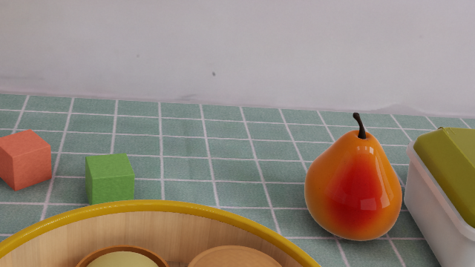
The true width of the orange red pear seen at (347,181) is 8 centimetres.
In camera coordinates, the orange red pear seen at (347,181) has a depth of 43 centimetres.
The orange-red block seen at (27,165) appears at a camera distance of 46 centimetres.
